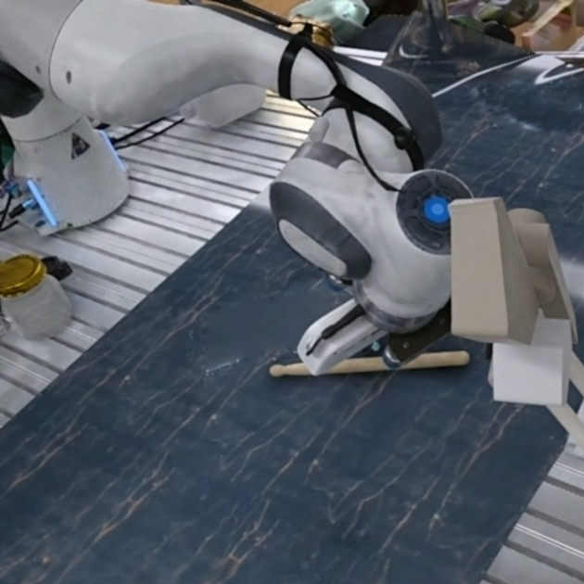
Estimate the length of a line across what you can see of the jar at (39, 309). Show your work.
Real size ≈ 7.3 cm
Endpoints: (14, 322), (66, 297)
Apparent size = √((66 - 14)² + (322 - 297)²) = 58 px
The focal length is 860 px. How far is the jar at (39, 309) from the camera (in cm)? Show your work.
Distance = focal length · real size / apparent size = 860 · 7.3 / 58 = 108.2 cm
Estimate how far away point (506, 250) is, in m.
0.309
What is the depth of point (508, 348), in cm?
37.6
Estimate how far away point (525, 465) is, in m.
0.834
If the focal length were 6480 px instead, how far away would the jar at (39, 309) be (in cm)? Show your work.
Distance = focal length · real size / apparent size = 6480 · 7.3 / 58 = 815.6 cm
